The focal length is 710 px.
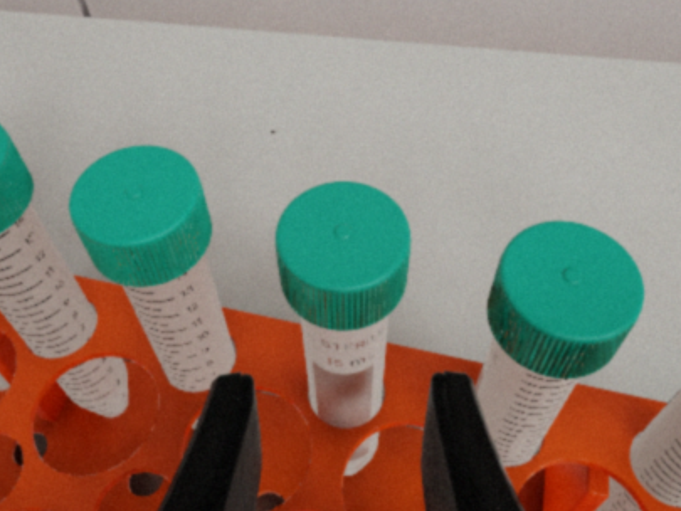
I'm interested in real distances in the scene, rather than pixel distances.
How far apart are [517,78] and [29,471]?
0.797ft

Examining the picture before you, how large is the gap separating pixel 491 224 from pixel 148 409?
136mm

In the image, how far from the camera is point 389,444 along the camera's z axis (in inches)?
8.30

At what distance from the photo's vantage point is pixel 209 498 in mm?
97

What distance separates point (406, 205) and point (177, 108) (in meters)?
0.11

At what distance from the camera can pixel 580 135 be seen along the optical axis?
287 mm

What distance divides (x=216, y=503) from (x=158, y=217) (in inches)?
1.79

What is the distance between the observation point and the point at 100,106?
0.30 metres

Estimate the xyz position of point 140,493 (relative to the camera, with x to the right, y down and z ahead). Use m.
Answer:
(-0.058, 0.068, 0.212)

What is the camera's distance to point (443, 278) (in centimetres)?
25.1

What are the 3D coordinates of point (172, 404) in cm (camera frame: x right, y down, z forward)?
(-3.8, 3.4, 16.5)

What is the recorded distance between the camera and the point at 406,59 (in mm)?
314

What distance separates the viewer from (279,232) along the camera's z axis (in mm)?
114

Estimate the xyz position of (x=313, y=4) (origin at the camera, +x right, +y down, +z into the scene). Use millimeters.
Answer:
(-13, -125, 342)

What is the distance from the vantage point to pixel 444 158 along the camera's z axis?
281 millimetres

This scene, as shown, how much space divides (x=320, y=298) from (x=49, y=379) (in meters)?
0.09

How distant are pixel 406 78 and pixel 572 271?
21.5cm

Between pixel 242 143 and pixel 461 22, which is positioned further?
pixel 461 22

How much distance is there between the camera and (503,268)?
0.361ft
